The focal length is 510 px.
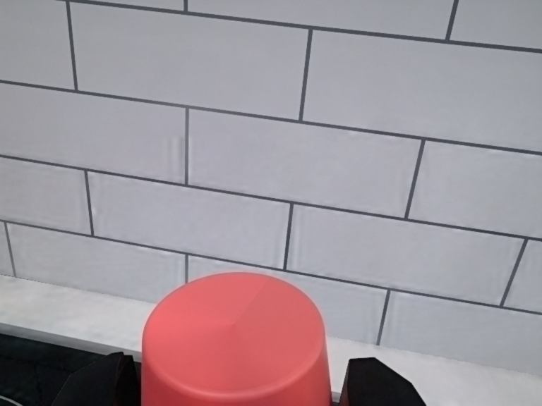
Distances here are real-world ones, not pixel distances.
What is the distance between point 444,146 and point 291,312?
135mm

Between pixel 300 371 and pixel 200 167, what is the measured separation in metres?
0.158

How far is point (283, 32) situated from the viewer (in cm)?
19.2

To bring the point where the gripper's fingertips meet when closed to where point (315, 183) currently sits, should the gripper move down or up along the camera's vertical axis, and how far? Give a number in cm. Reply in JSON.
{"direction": "up", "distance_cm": 4.5}

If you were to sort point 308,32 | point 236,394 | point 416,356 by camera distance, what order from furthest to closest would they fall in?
1. point 416,356
2. point 308,32
3. point 236,394

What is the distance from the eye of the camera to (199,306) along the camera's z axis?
90mm

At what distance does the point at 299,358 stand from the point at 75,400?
0.038 metres

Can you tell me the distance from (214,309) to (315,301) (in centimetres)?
16.3

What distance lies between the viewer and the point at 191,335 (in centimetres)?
8.4

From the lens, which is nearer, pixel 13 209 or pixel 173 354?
pixel 173 354

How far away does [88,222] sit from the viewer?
9.91 inches

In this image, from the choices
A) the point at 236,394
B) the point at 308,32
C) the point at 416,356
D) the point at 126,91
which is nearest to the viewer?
the point at 236,394

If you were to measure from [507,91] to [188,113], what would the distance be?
0.125 metres

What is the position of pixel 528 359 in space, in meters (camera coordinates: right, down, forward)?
(0.121, 0.074, 0.239)

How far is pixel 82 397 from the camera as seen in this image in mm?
84

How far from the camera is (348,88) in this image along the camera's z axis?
197 millimetres

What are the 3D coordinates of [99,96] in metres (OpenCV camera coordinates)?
(-0.074, -0.046, 0.219)

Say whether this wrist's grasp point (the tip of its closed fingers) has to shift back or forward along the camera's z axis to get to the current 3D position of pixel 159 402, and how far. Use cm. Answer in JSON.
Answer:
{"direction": "back", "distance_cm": 2.5}

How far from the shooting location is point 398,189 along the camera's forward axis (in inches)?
8.36

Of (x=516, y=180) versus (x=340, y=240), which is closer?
(x=516, y=180)

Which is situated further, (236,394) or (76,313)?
(76,313)

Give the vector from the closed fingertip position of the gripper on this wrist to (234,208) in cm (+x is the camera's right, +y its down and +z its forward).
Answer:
(-1.0, -3.5, 12.7)

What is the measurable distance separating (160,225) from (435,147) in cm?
13.0

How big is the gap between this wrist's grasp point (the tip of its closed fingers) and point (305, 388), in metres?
0.029

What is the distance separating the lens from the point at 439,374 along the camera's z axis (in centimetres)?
23.8

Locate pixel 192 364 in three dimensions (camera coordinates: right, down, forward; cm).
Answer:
(-1.2, 2.5, 7.9)

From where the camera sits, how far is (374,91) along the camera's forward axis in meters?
0.196
